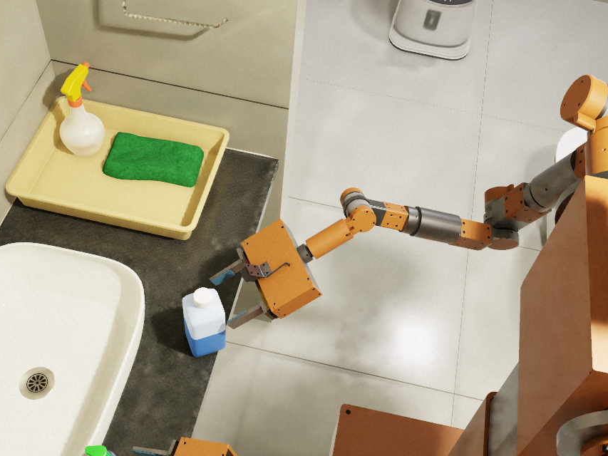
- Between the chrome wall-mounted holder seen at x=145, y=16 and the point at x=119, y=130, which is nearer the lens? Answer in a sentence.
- The chrome wall-mounted holder seen at x=145, y=16 is in front.
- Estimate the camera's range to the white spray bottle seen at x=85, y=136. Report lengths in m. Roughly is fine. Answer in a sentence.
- That's 1.6 m.
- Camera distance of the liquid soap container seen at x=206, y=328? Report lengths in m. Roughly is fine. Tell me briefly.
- Roughly 1.3 m.
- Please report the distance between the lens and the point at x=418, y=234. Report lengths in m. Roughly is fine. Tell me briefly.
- 1.4 m.
